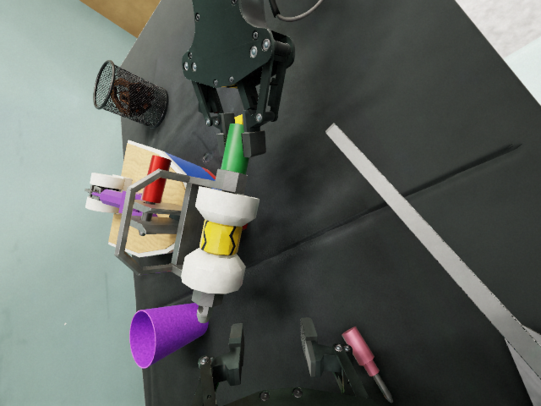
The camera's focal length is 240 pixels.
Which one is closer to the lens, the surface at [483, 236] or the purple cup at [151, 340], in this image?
surface at [483, 236]
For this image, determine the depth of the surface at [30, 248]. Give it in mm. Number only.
568
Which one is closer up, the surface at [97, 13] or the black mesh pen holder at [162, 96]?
black mesh pen holder at [162, 96]
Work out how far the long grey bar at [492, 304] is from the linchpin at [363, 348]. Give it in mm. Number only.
130
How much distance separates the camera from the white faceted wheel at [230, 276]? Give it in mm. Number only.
175
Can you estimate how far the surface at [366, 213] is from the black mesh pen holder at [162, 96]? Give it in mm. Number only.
435
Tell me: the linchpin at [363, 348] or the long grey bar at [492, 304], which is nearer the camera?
long grey bar
